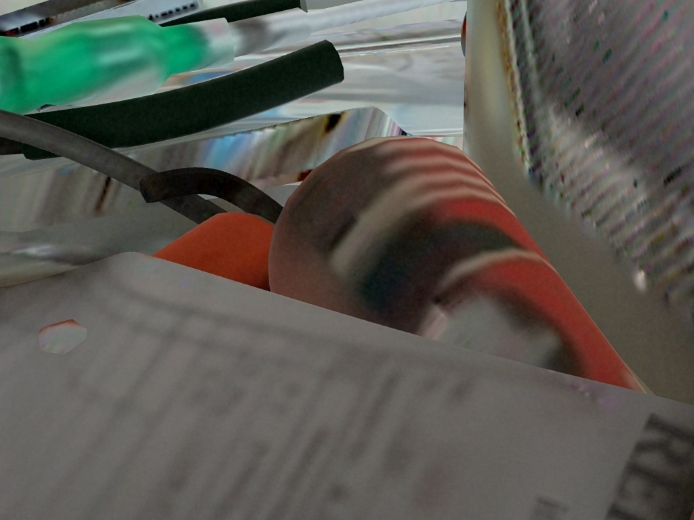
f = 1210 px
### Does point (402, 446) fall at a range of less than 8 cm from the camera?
No

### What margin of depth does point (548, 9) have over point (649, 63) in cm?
Roughly 3.1 cm

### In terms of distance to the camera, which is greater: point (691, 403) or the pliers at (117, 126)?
The pliers at (117, 126)

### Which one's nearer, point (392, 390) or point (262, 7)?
Point (392, 390)

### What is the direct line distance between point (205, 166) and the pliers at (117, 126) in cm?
Roughly 2.3 cm

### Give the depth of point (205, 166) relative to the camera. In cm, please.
Roughly 28.2 cm

